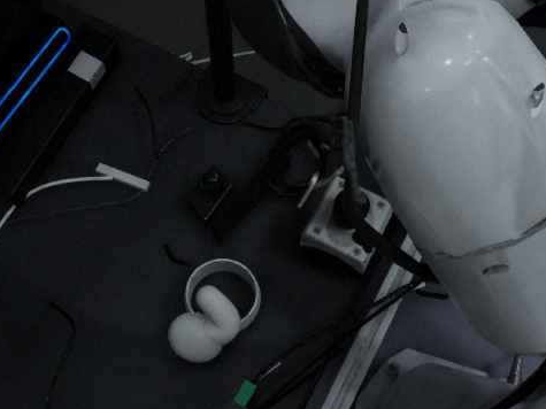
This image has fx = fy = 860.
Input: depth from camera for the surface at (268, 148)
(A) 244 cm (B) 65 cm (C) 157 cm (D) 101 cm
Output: D
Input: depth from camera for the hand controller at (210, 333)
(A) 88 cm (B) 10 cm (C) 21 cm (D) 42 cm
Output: A
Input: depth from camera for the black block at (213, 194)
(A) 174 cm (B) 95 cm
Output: B
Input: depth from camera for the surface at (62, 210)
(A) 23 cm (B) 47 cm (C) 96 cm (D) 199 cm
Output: C
